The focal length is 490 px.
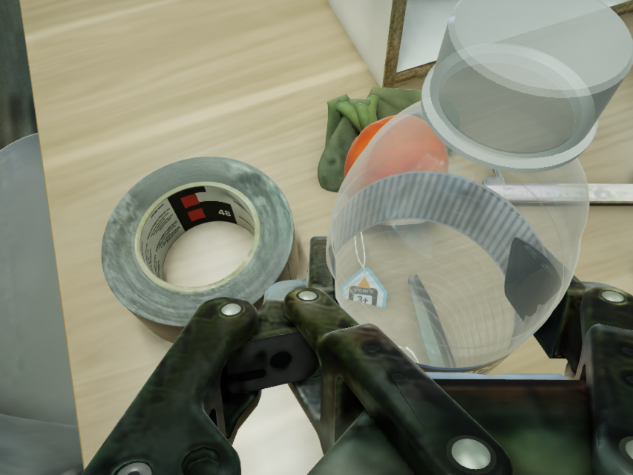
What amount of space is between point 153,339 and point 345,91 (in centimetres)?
26.9

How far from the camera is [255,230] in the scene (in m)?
0.323

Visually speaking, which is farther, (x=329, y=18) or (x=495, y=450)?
(x=329, y=18)

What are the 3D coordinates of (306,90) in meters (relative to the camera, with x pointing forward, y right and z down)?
(0.449, -0.009, -0.135)

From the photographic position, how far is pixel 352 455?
79mm

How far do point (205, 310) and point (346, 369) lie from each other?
39mm

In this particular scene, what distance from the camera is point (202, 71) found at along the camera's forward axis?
0.465 meters

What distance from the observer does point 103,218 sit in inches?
15.34

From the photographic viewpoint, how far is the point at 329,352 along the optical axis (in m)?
0.098

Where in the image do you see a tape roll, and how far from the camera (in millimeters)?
[222,198], 353 millimeters

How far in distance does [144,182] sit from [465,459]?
31.7cm

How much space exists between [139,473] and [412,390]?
4.5 centimetres

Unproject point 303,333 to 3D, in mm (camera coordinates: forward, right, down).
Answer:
(111, -3, 22)

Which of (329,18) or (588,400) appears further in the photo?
(329,18)

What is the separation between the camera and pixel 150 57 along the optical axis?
47.7 cm

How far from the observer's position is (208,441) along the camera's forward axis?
78mm

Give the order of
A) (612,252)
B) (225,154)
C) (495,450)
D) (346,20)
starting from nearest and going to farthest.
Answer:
(495,450) → (612,252) → (225,154) → (346,20)

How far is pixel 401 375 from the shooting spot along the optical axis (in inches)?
3.43
